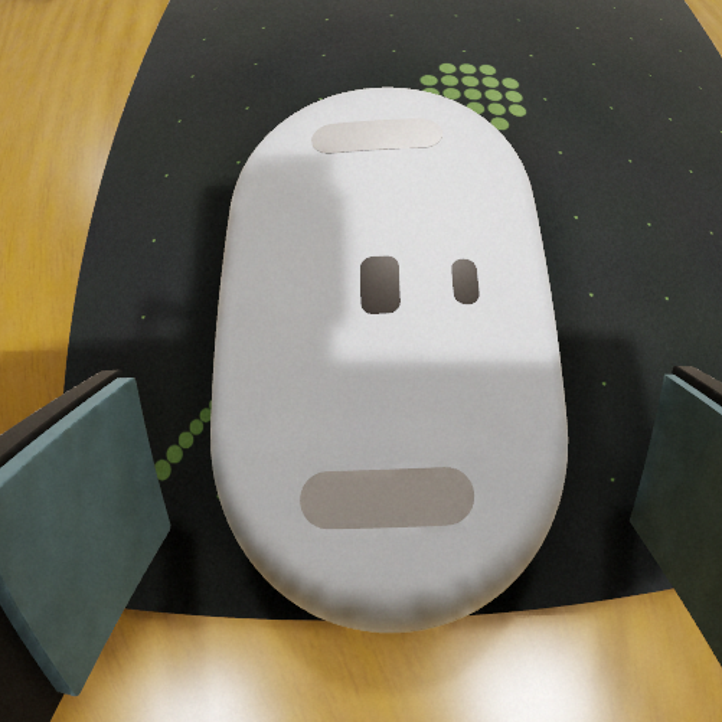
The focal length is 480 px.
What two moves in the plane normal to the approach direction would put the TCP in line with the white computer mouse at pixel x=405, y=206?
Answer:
0.1 cm to the right, then 3.7 cm up
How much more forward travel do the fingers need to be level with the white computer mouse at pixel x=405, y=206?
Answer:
around 1.7 cm
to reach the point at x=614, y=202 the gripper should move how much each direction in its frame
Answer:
5.3 cm to the right, then 4.3 cm up, then 4.8 cm forward
